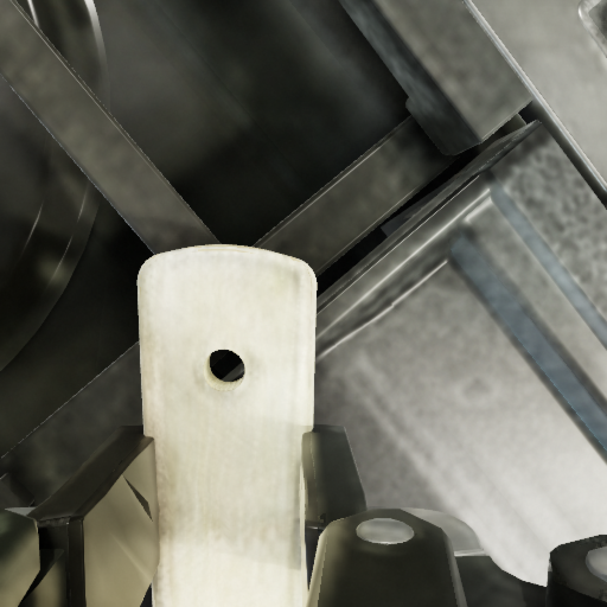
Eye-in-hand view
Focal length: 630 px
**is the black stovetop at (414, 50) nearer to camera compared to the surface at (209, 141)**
yes

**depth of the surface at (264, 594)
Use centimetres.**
Estimated at 9.7 cm.

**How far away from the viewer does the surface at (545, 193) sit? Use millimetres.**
The surface at (545, 193) sits about 122 mm away.

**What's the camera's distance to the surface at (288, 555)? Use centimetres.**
The camera is 9.6 cm from the surface at (288, 555).

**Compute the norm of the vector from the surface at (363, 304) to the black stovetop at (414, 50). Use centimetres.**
4.7 cm or so.

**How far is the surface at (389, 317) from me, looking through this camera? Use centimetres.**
The surface at (389, 317) sits about 12.6 cm away.

